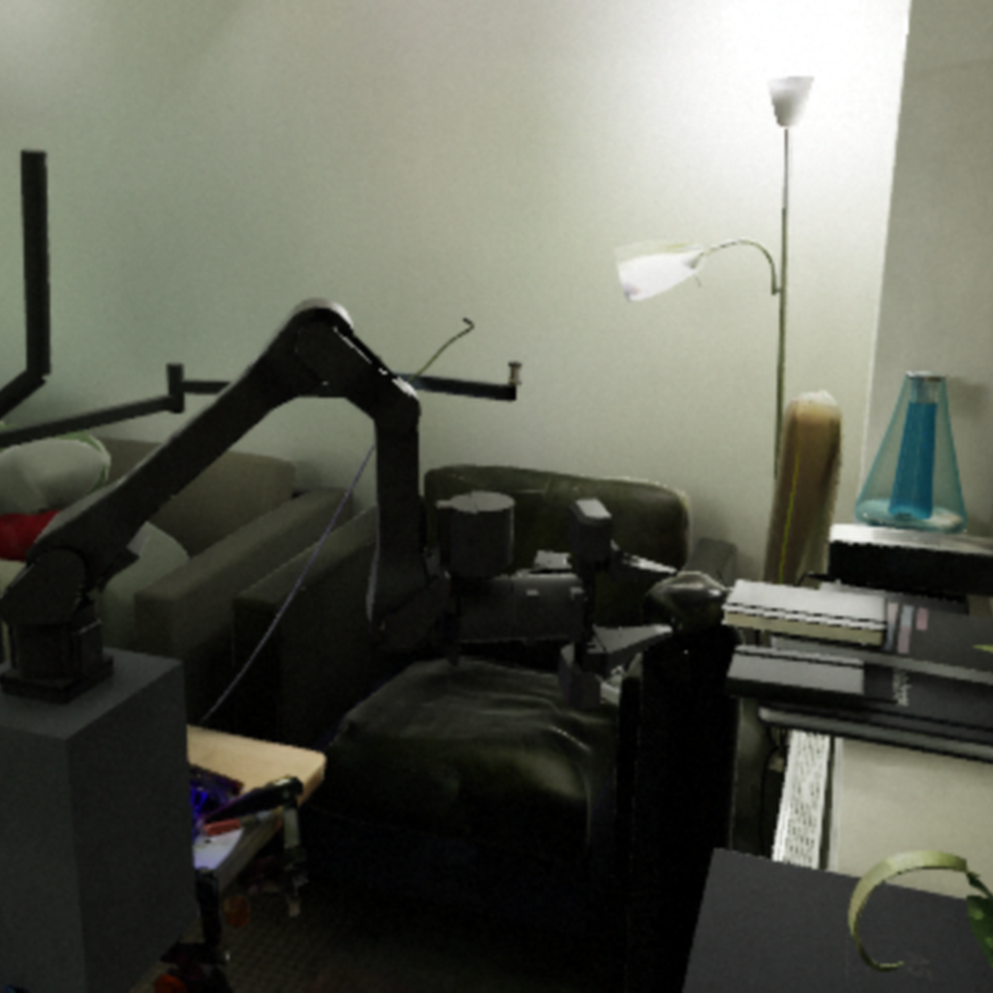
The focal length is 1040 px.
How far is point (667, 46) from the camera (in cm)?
226.6
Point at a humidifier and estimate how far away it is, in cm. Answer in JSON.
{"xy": [899, 493], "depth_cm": 112.9}
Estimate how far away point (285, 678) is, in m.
2.03
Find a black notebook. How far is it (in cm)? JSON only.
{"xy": [841, 680], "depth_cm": 82.5}
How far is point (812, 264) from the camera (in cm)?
227.7
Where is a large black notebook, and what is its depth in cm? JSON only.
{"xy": [904, 723], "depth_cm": 80.1}
